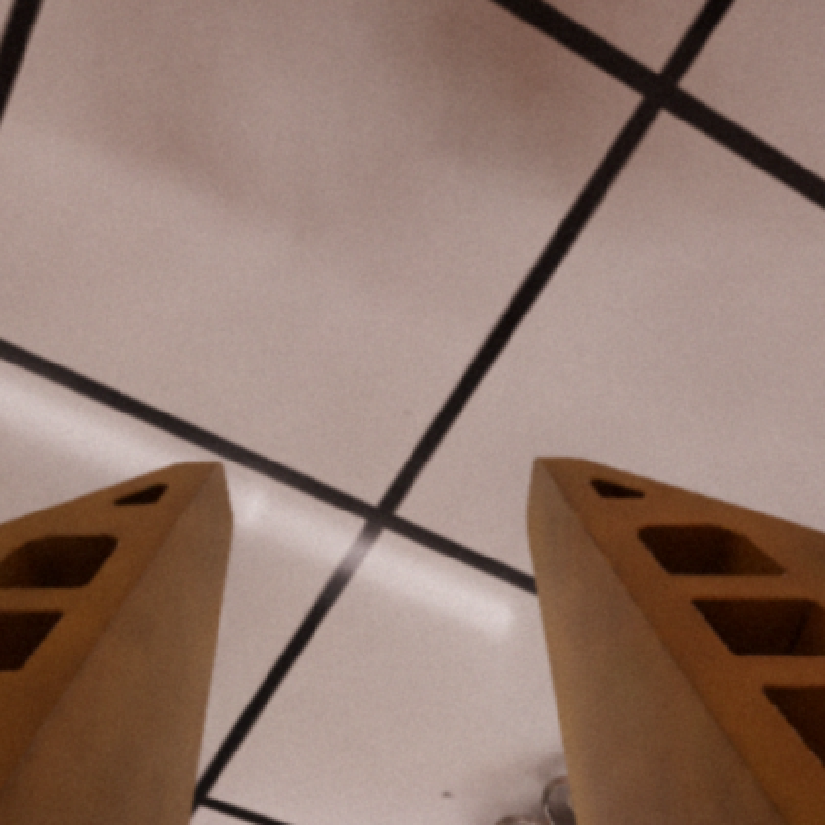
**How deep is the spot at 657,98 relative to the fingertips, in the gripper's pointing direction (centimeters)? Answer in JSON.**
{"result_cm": 5.2}

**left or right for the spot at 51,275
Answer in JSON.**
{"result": "left"}

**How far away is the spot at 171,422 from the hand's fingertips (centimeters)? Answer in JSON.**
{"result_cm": 6.1}

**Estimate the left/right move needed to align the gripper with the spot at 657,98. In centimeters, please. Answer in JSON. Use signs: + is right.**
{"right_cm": 4.9}

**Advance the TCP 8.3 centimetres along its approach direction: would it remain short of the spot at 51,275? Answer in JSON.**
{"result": false}

